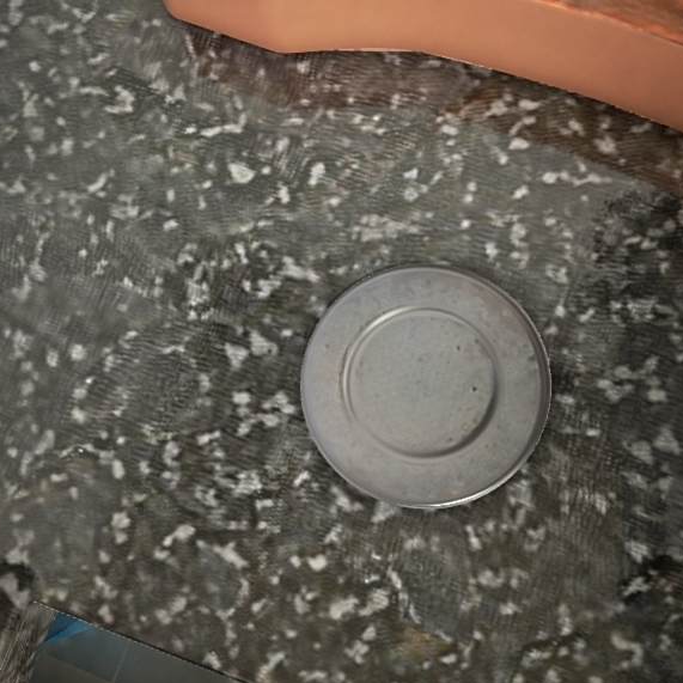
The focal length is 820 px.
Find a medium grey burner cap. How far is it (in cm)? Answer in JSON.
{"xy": [422, 361], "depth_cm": 33.2}
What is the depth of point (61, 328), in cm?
35.2
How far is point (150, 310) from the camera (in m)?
0.35
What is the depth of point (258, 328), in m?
0.34
